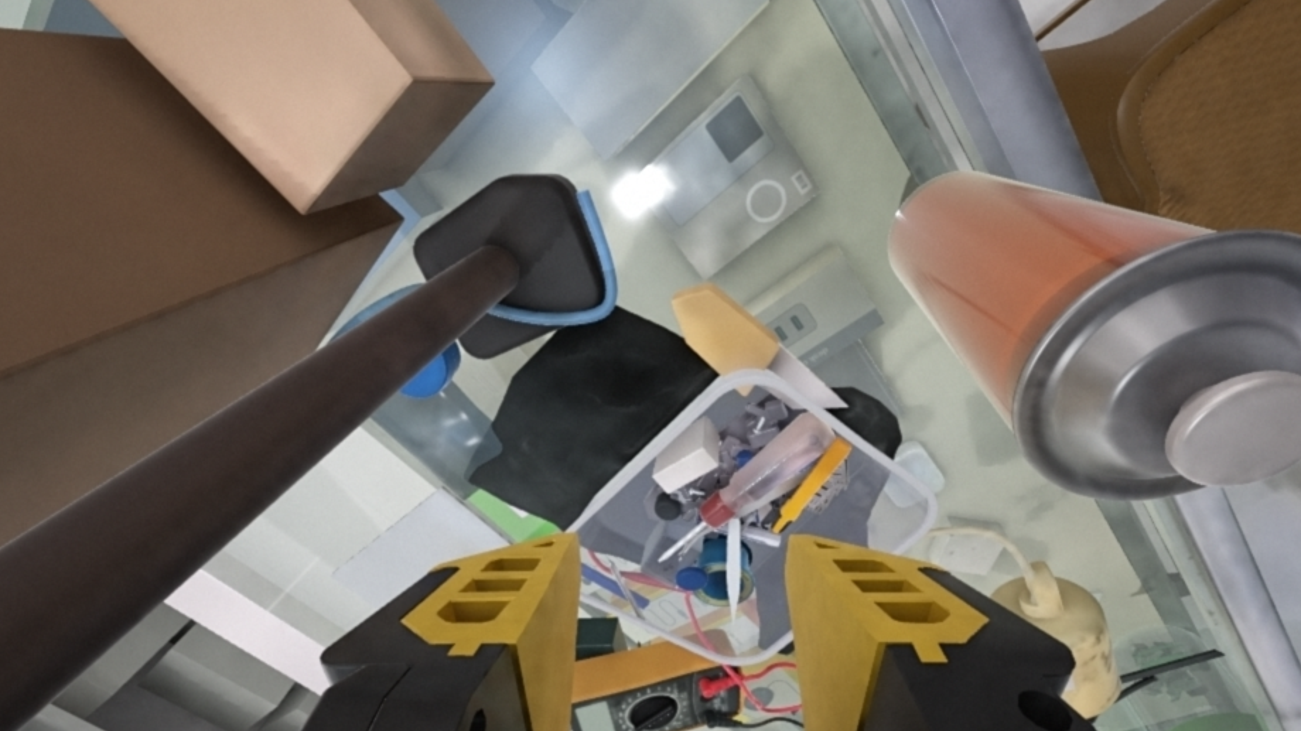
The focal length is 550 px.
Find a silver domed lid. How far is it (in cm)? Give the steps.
Position in the image: (1187, 375)
Endpoints: (1170, 244), (1209, 486)
Size in the image = √((1209 - 1170)² + (486 - 244)²) = 245 px
Actual size ≈ 4.9 cm
Distance from the camera = focal length · actual size / size in the image = 550 · 4.9 / 245 = 11.0 cm
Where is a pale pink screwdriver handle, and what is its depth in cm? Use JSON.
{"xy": [768, 475], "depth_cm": 28.8}
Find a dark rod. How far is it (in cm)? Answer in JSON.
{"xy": [9, 636], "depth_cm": 8.1}
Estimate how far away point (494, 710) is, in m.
0.073
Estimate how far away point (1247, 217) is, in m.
0.561
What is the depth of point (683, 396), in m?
0.303
